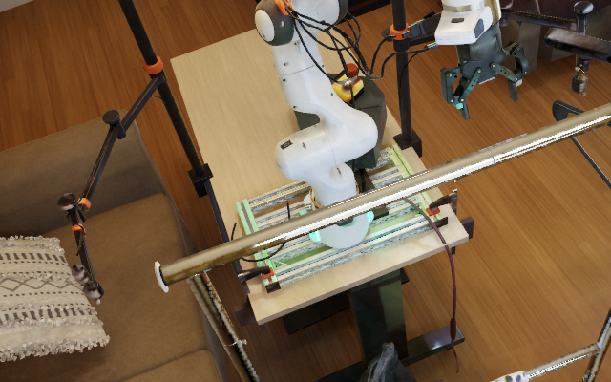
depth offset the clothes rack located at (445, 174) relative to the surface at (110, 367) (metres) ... -1.3
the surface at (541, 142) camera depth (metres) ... 0.8
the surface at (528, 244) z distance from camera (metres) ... 2.6
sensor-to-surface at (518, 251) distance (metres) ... 2.6
